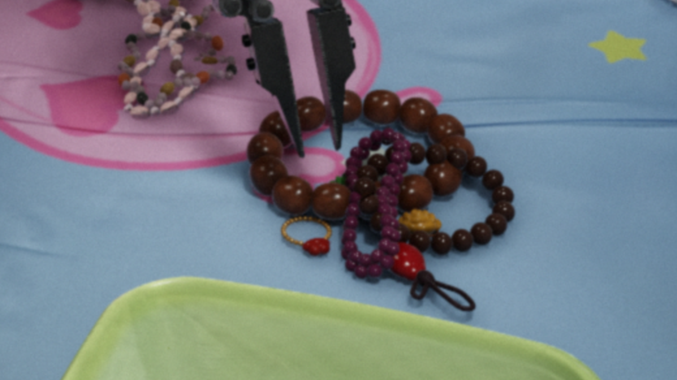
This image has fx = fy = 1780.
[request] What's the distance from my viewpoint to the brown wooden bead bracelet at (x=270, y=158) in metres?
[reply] 0.789 m
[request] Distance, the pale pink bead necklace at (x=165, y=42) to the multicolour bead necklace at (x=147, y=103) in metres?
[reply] 0.057 m
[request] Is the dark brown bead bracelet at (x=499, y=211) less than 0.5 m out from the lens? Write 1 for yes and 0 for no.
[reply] 0
